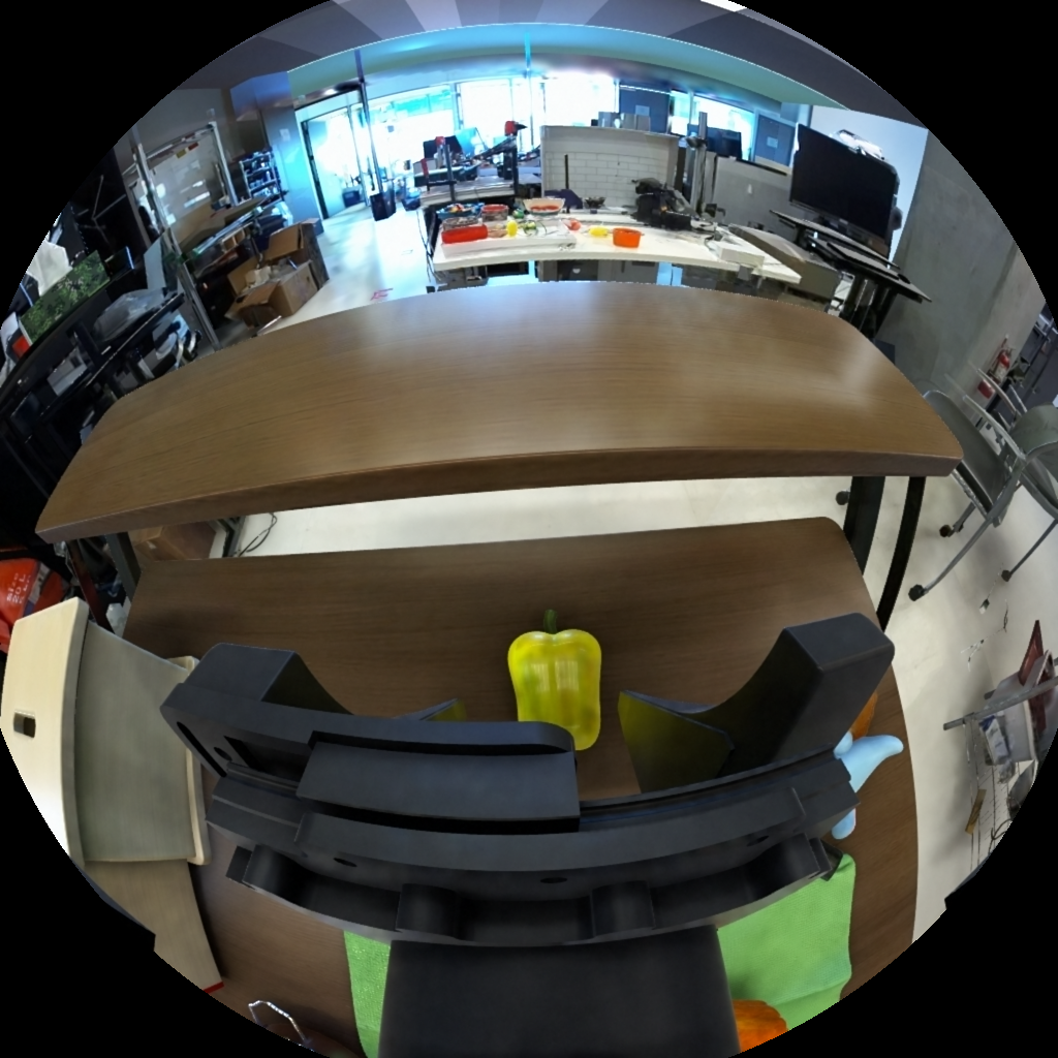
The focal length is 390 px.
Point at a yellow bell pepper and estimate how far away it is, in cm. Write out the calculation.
Location: (559, 675)
Endpoints: (511, 679), (599, 680)
Apparent size = sqrt((599 - 511)**2 + (680 - 679)**2) = 88 px
Actual size ~ 4.0 cm
Distance = focal length * actual size / apparent size = 390 * 4.0 / 88 = 17.7 cm
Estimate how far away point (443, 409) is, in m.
0.128
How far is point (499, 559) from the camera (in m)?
0.242
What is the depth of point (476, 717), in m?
0.189
